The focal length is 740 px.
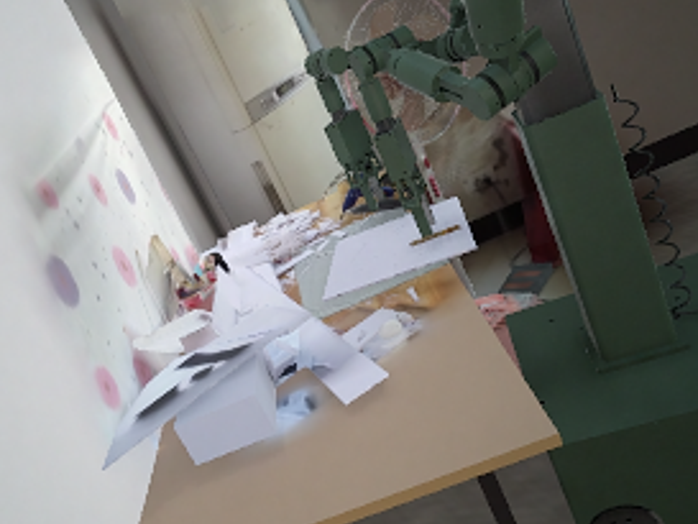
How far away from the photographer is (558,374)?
1.633m

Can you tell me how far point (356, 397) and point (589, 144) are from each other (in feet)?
2.174

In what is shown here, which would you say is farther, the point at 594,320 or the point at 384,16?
the point at 384,16

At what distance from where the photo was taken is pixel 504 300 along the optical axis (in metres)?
2.095

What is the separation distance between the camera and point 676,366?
1.515m

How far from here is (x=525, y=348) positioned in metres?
1.766

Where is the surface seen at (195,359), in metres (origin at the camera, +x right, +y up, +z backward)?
(-0.261, -0.165, -1.231)

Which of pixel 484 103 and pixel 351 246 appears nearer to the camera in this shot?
pixel 484 103

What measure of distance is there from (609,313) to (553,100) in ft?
1.463

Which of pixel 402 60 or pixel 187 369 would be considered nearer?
pixel 187 369

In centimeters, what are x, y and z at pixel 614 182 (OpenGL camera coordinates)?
(48.2, 14.4, -143.3)

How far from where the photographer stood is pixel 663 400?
144.5 cm

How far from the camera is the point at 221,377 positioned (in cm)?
112.9

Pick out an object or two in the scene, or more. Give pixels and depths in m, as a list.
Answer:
- white foam board (349,262): 1.622 m
- grey cutting mat (308,277): 1.655 m

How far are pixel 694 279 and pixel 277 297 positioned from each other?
0.934m

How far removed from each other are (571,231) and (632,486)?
1.637 ft

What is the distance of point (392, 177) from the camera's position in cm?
143.7

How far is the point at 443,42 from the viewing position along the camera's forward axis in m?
1.658
